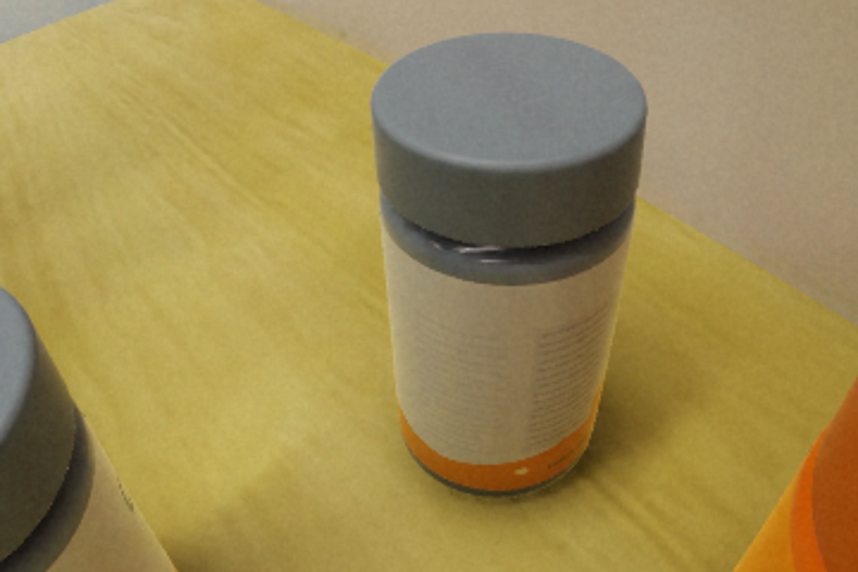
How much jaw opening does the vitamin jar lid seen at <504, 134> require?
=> Approximately 1.8 in.
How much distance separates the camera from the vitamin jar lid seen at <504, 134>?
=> I'd say 4.7 in.
